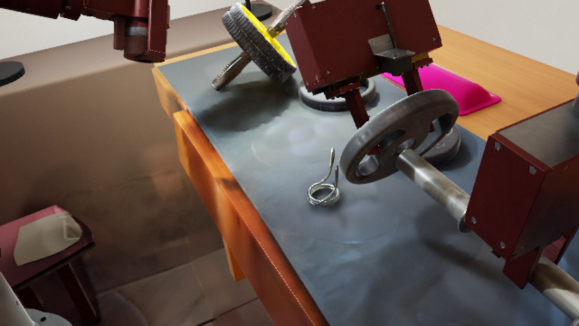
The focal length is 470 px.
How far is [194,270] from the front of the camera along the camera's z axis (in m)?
1.550

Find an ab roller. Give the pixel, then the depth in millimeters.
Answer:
(273,66), 854 millimeters

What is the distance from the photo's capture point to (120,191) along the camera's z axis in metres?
1.338

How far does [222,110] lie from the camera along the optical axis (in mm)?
875

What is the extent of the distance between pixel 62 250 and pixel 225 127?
1.816 feet

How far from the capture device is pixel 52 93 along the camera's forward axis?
112.7cm

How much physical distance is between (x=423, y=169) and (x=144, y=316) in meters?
1.177

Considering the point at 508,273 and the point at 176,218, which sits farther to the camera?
the point at 176,218

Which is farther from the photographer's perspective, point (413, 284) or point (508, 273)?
point (413, 284)

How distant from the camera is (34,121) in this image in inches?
44.90

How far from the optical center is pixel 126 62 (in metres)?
1.171

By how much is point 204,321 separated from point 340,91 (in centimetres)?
108.9

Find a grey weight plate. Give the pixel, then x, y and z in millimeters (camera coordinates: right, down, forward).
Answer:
(410,123), at (124, -40, 479)

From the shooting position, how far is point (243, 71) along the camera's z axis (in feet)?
3.313

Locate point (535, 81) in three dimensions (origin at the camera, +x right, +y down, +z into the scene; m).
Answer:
(0.454, -0.150, 0.862)

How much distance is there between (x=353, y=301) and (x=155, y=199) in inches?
40.29

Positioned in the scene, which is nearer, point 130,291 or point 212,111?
point 212,111

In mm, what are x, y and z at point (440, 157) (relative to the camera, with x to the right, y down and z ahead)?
(214, -8, 664)

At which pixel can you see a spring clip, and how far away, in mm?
(317, 185), 649 mm

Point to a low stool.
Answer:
(14, 276)

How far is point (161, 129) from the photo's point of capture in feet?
4.264
